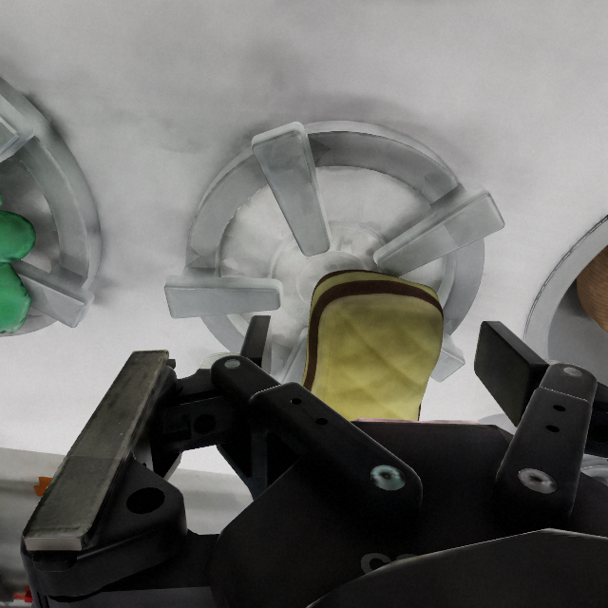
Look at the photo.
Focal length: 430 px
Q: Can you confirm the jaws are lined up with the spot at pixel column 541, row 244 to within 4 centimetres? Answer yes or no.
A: No
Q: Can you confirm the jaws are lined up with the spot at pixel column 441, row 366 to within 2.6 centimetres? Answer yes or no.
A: No
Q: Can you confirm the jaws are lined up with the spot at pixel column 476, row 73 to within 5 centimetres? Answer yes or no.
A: No
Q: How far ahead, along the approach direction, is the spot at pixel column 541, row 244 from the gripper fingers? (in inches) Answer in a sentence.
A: The remaining forward travel before the fingers are even with the spot at pixel column 541, row 244 is 1.2 inches.
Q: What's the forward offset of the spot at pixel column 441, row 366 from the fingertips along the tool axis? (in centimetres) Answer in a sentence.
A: Moving straight along its axis, the tool tip reaches the level of the spot at pixel column 441, row 366 after 1.9 centimetres.
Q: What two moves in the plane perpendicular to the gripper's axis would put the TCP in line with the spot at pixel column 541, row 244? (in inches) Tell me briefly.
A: Move 3.1 inches right and 1.1 inches up.
